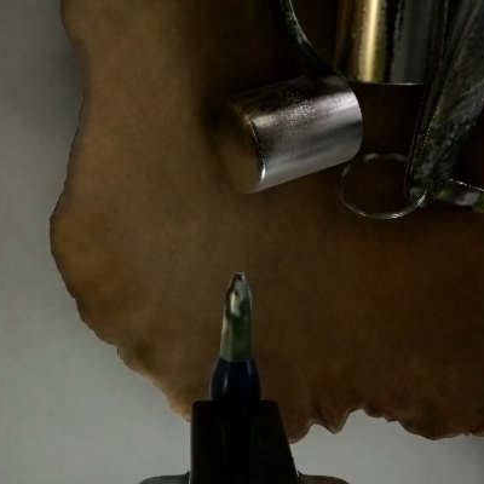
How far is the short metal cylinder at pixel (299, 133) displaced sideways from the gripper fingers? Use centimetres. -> Right 2.3 cm.
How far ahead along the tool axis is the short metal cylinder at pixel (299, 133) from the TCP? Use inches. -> Around 2.7 in.
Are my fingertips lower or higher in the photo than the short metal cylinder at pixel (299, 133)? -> Lower.
